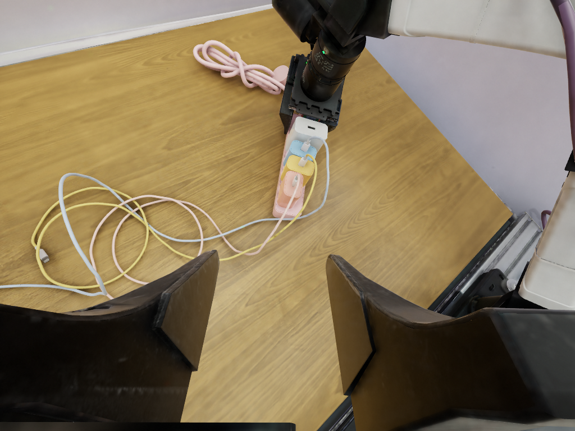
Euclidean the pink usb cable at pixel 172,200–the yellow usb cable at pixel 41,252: 17 cm
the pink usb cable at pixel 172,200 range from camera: 40 cm
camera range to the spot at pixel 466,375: 4 cm
